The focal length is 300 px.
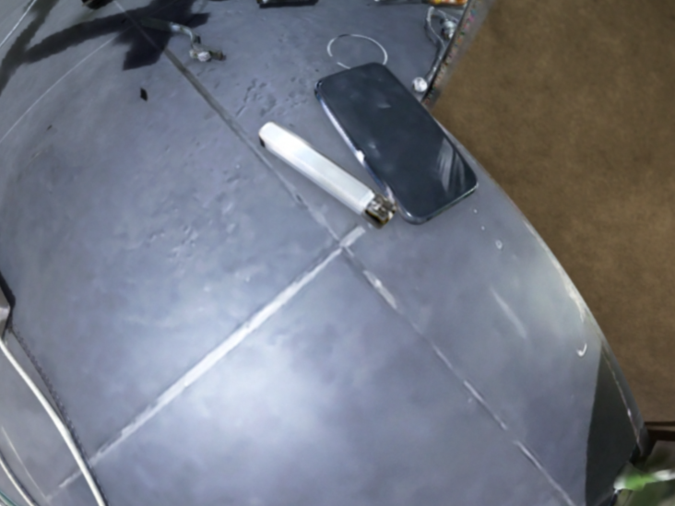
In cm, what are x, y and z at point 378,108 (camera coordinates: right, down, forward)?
(3.4, -12.0, 23.1)

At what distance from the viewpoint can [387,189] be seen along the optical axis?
21.5cm

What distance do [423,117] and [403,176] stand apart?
65 millimetres

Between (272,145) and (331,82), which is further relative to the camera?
(331,82)

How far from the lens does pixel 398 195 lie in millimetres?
214

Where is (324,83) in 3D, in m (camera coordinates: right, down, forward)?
(-0.012, -0.145, 0.232)

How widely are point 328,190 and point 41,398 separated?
29.7cm

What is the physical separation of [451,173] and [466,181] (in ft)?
0.04

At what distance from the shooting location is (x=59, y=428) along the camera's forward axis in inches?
5.59

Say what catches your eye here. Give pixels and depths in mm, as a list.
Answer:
- white lighter (372, 202): 201 mm
- black mobile phone (429, 167): 222 mm

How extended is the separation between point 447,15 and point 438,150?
24.2 cm

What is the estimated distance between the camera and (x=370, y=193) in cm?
20.2

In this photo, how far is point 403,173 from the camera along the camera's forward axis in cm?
21.8

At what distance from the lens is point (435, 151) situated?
227 mm

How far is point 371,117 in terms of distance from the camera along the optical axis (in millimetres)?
228

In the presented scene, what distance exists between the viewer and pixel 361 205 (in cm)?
20.1
